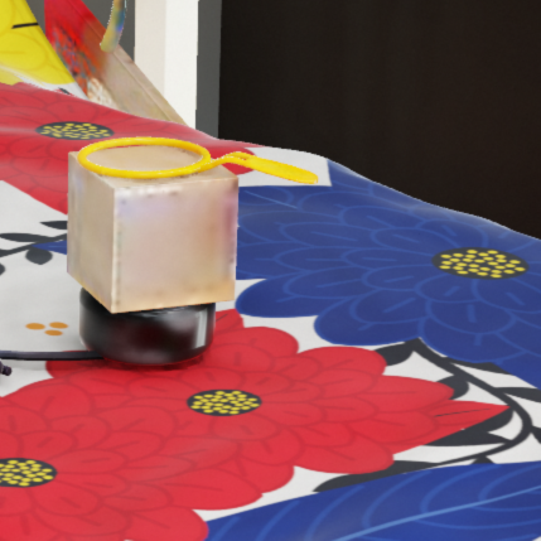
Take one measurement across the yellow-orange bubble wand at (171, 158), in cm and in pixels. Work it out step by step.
Physical size ~ 9.0 cm
Edge pixels: (77, 156), (278, 162)
Apparent size = sqrt((278 - 77)**2 + (162 - 156)**2) = 201 px
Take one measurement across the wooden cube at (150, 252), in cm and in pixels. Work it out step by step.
Physical size ~ 5.9 cm
Edge pixels: (148, 308), (153, 179)
Apparent size = sqrt((153 - 148)**2 + (308 - 179)**2) = 129 px
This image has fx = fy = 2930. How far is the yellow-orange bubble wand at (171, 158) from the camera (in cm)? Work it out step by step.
Depth = focal length * physical size / apparent size = 2930 * 9.0 / 201 = 131.2 cm
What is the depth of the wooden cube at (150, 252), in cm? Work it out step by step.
Depth = focal length * physical size / apparent size = 2930 * 5.9 / 129 = 134.0 cm
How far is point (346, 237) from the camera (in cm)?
148.4
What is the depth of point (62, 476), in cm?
119.9
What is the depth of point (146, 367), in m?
1.315
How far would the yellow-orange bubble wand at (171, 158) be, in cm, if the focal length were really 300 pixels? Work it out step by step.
Depth = focal length * physical size / apparent size = 300 * 9.0 / 201 = 13.4 cm
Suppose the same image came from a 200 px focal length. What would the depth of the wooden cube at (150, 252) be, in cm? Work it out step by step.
Depth = focal length * physical size / apparent size = 200 * 5.9 / 129 = 9.1 cm
